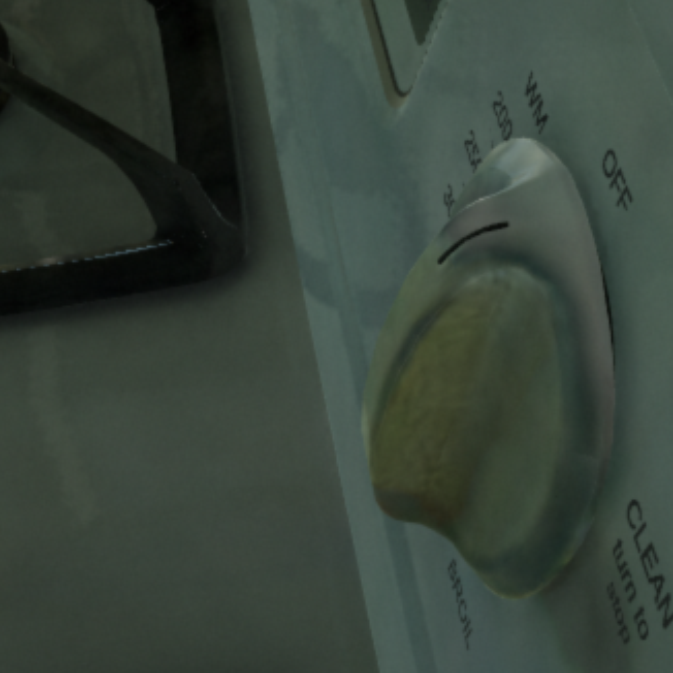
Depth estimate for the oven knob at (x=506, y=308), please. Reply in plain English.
The camera is 17.5 cm from the oven knob at (x=506, y=308).

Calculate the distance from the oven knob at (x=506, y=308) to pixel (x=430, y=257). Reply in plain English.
Straight line: 1.2 cm.

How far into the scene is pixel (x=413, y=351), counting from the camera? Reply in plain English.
17.9 cm, roughly.

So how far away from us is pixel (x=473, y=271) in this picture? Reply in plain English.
The depth is 17.2 cm.

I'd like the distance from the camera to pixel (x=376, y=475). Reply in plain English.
Close to 19.3 cm.

